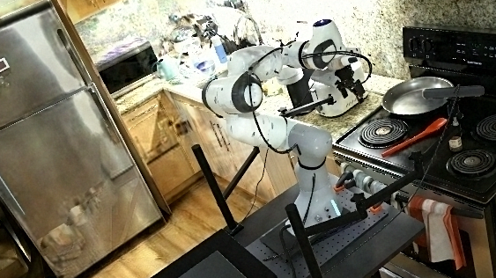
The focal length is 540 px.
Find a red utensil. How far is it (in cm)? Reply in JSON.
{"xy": [429, 130], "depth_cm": 219.4}
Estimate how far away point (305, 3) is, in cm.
303.7
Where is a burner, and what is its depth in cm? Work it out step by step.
Pixel: (471, 164)
Edges: (452, 165), (495, 159)
Size in pixels = √((495 − 452)² + (165 − 159)²) = 43 px
True size ≈ 14.7 cm
Distance from the camera = focal length × true size / size in pixels = 540 × 14.7 / 43 = 184.6 cm
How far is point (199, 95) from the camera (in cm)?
342.7
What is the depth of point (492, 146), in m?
2.004
